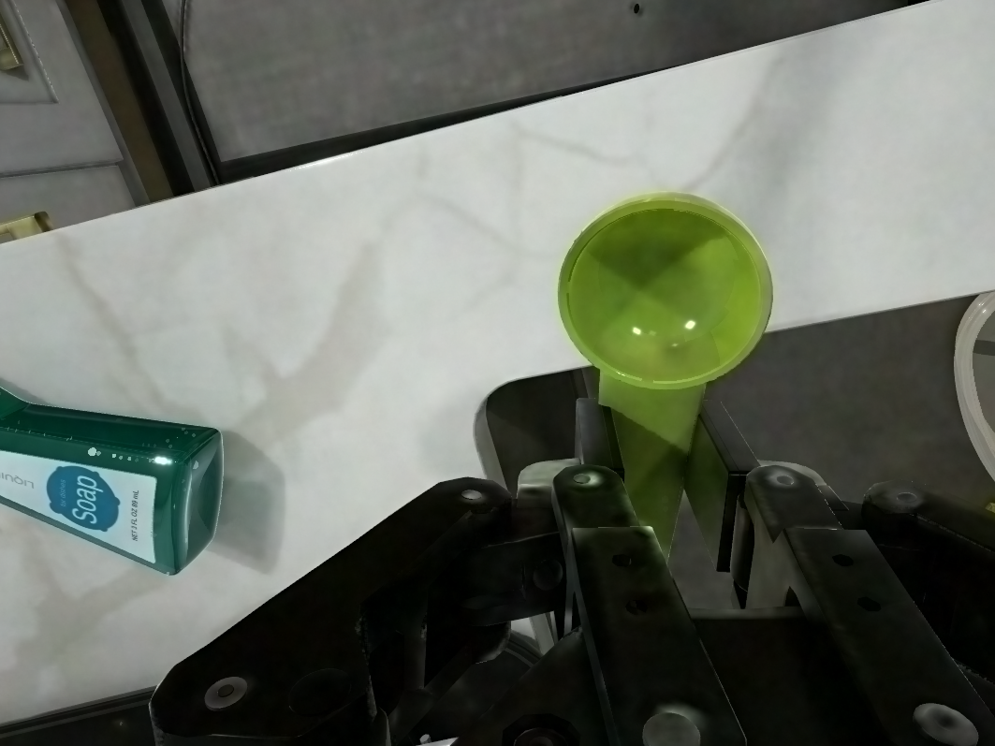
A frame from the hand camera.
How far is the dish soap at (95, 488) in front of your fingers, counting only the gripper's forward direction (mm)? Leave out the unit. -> 75
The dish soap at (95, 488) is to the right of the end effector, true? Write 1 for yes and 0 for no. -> 0
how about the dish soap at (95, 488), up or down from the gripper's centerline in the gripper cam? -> down
